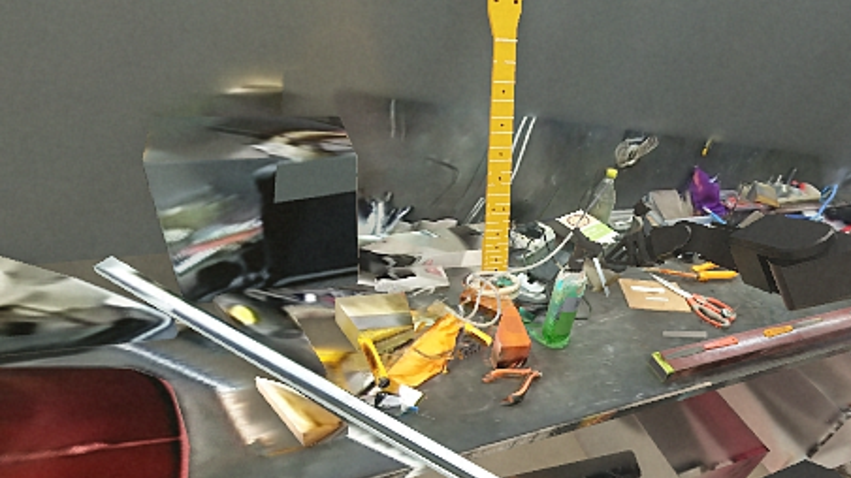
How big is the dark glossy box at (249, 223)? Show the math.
Real size ≈ 31.1 cm
Endpoints: (249, 117), (249, 289)
Size in the image = 289 - 117 = 172 px
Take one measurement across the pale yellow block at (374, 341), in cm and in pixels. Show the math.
Real size ≈ 10.9 cm
Endpoints: (352, 343), (413, 338)
Size in the image = √((413 - 352)² + (343 - 338)²) = 61 px
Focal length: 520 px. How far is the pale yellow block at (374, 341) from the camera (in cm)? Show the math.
Distance from the camera = focal length · real size / size in the image = 520 · 10.9 / 61 = 92.9 cm
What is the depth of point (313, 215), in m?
0.922
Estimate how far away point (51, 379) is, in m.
0.775
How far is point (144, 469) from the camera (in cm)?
69.4
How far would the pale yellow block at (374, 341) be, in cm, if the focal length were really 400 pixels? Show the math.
Distance from the camera = focal length · real size / size in the image = 400 · 10.9 / 61 = 71.5 cm
